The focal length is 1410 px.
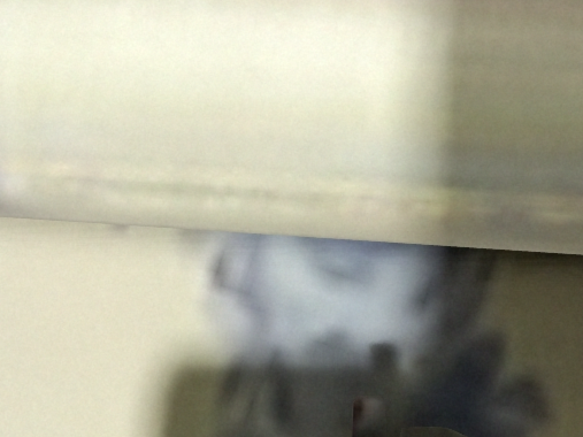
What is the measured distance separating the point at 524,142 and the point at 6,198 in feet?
0.112

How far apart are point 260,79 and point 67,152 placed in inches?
0.52

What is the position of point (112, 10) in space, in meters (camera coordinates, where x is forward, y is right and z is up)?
(0.090, -0.011, 0.013)

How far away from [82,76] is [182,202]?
1.1 centimetres

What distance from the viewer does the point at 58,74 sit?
0.089 meters

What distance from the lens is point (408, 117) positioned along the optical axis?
0.292 feet

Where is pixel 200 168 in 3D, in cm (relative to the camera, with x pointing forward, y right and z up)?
(9.1, -0.6, 0.3)

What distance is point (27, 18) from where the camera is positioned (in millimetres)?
90

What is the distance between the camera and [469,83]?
0.291ft

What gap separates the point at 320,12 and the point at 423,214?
1.5 centimetres

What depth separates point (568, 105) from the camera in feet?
0.291

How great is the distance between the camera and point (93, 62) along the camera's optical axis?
0.089 m

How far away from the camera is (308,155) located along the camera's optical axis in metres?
0.090

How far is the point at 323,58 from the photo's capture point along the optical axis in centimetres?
8.9

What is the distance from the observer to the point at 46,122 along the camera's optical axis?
3.54 inches

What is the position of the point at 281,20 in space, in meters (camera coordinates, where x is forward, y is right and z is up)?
(0.090, -0.001, 0.013)
